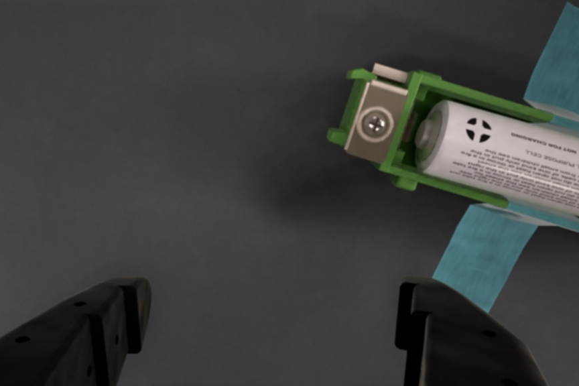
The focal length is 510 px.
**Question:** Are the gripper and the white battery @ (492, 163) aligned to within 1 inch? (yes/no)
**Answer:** No

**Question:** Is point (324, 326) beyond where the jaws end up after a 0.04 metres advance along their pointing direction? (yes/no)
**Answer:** No

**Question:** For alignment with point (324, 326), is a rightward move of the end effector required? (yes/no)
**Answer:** Yes

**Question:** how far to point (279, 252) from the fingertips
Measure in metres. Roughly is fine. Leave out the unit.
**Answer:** 0.03

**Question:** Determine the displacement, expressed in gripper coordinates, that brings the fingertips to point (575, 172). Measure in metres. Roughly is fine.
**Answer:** 0.06 right / 0.02 up / 0.01 forward

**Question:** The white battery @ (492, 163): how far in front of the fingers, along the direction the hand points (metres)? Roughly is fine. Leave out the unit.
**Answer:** 0.01

